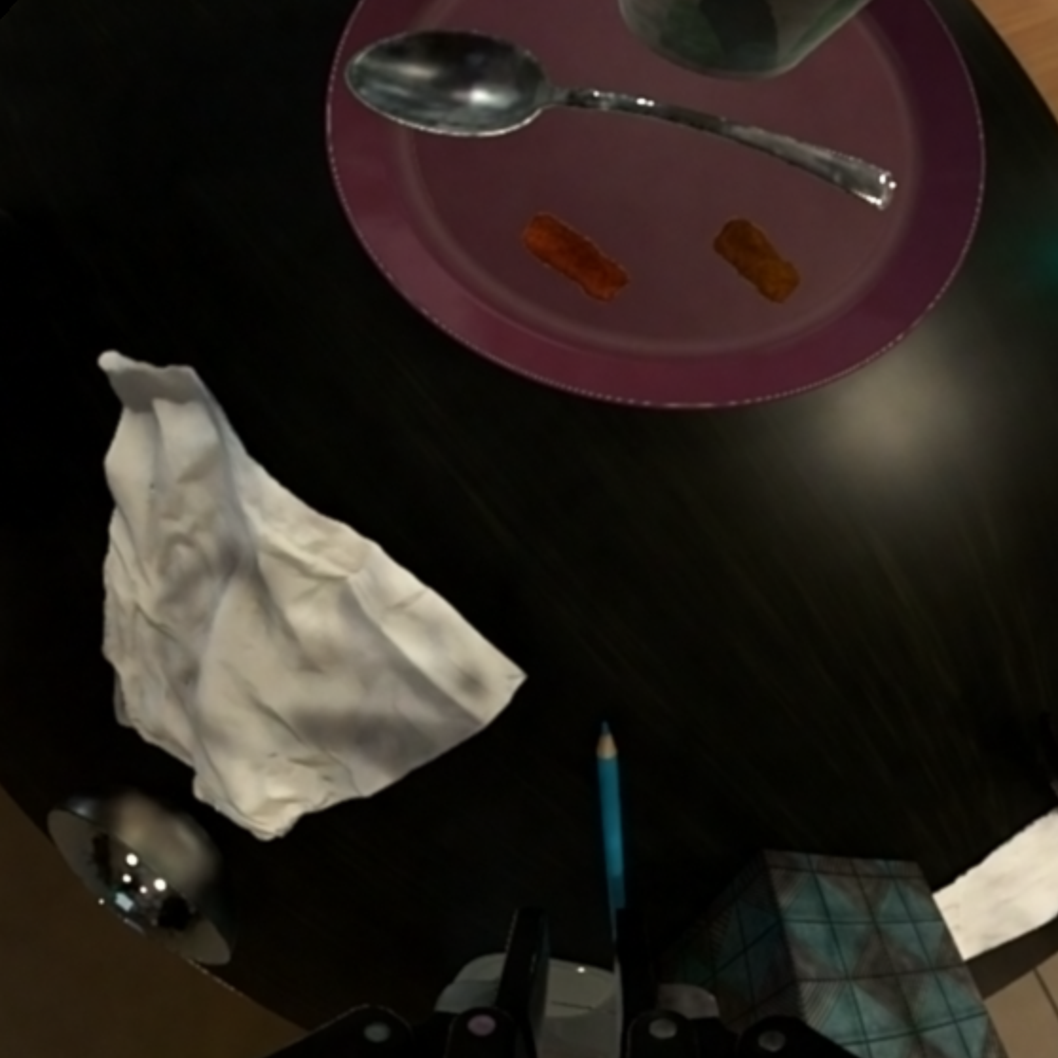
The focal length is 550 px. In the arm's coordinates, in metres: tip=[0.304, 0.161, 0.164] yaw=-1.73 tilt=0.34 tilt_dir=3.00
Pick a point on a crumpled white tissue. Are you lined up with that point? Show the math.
Crumpled white tissue: at (291, 679)
Going straight down, the gripper lands at: (584, 733)
Error right in the image: about -0.108 m
Error up in the image: about 0.024 m
Image right, in the arm's axes = (cos(yaw), sin(yaw)) = (cos(-1.73), sin(-1.73)) = (-0.159, -0.987)
Image up, in the arm's axes = (-sin(yaw), cos(yaw)) = (0.987, -0.159)
Move = error right * image right + error up * image up = -0.108 * (-0.159, -0.987) + 0.024 * (0.987, -0.159) = (0.041, 0.103) m
New position = tip + move = (0.304, 0.161) + (0.041, 0.103) = (0.345, 0.264) m
Length of the move = sqrt(0.041^2 + 0.103^2) = 0.111 m
Lined up (within 0.02 m)? 0.111 >= 0.02, so no
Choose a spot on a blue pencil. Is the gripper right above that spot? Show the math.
Blue pencil: at (611, 821)
Going straight down, the gripper lands at: (584, 733)
Error right in the image: about 0.010 m
Error up in the image: about -0.042 m
Image right, in the arm's axes = (cos(yaw), sin(yaw)) = (cos(-1.73), sin(-1.73)) = (-0.159, -0.987)
Image up, in the arm's axes = (-sin(yaw), cos(yaw)) = (0.987, -0.159)
Move = error right * image right + error up * image up = 0.010 * (-0.159, -0.987) + (-0.042) * (0.987, -0.159) = (-0.043, -0.003) m
New position = tip + move = (0.304, 0.161) + (-0.043, -0.003) = (0.261, 0.158) m
Length of the move = sqrt((-0.043)^2 + (-0.003)^2) = 0.043 m
Lined up (within 0.02 m)? 0.043 >= 0.02, so no
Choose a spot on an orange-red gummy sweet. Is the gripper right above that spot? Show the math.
Orange-red gummy sweet: at (571, 262)
Going straight down, the gripper lands at: (584, 733)
Error right in the image: about -0.003 m
Error up in the image: about 0.157 m
Image right, in the arm's axes = (cos(yaw), sin(yaw)) = (cos(-1.73), sin(-1.73)) = (-0.159, -0.987)
Image up, in the arm's axes = (-sin(yaw), cos(yaw)) = (0.987, -0.159)
Move = error right * image right + error up * image up = -0.003 * (-0.159, -0.987) + 0.157 * (0.987, -0.159) = (0.155, -0.022) m
New position = tip + move = (0.304, 0.161) + (0.155, -0.022) = (0.459, 0.139) m
Length of the move = sqrt(0.155^2 + (-0.022)^2) = 0.157 m
Lined up (within 0.02 m)? 0.157 >= 0.02, so no
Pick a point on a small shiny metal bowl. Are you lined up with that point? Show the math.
Small shiny metal bowl: at (122, 854)
Going straight down, the gripper lands at: (584, 733)
Error right in the image: about -0.283 m
Error up in the image: about -0.115 m
Image right, in the arm's axes = (cos(yaw), sin(yaw)) = (cos(-1.73), sin(-1.73)) = (-0.159, -0.987)
Image up, in the arm's axes = (-sin(yaw), cos(yaw)) = (0.987, -0.159)
Move = error right * image right + error up * image up = -0.283 * (-0.159, -0.987) + (-0.115) * (0.987, -0.159) = (-0.069, 0.298) m
New position = tip + move = (0.304, 0.161) + (-0.069, 0.298) = (0.235, 0.459) m
Length of the move = sqrt((-0.069)^2 + 0.298^2) = 0.306 m
Lined up (within 0.02 m)? 0.306 >= 0.02, so no
